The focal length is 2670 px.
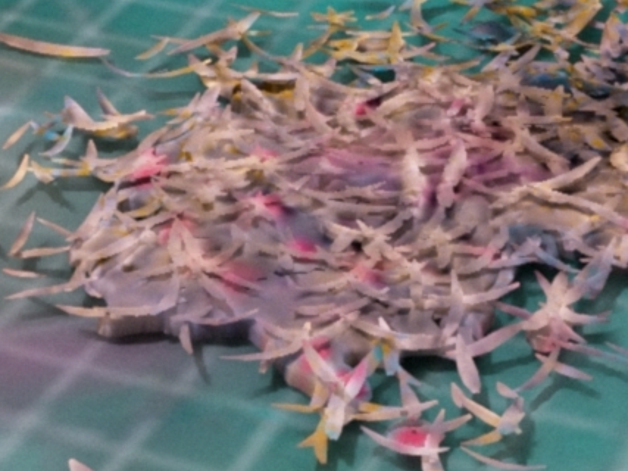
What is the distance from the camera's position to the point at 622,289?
32.1 centimetres

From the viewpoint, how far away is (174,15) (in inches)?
15.05

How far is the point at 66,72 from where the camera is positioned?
36.7 cm

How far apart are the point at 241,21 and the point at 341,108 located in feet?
0.099

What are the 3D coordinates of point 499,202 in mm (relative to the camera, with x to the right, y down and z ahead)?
(23, -4, 330)

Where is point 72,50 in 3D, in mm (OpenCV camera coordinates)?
(-33, -26, 370)

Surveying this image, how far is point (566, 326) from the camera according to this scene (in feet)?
1.007

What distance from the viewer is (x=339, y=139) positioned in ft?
1.120

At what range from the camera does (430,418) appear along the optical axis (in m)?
0.298

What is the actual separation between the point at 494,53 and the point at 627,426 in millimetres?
89

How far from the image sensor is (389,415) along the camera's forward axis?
0.292 metres

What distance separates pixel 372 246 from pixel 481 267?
0.014 metres

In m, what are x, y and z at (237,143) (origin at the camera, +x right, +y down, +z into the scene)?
(-0.010, -0.012, 0.342)

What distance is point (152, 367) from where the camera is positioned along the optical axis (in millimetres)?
306

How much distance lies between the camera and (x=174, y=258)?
318 millimetres
